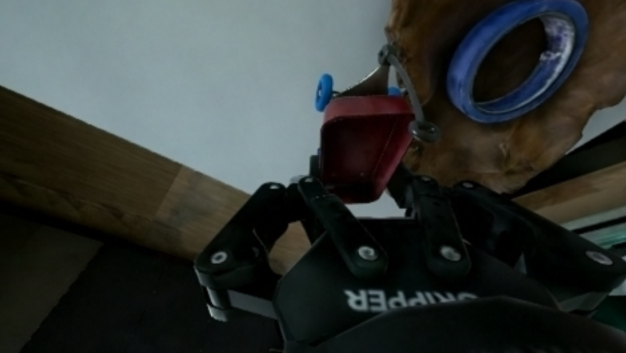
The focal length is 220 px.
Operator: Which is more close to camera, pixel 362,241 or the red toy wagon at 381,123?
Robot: pixel 362,241
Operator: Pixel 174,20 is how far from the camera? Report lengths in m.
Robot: 0.186
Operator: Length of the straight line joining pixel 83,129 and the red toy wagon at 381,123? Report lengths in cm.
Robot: 143.2
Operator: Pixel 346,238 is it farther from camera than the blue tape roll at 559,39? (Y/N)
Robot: N
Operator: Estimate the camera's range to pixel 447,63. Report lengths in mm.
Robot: 211
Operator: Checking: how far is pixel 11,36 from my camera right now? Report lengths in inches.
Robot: 7.2
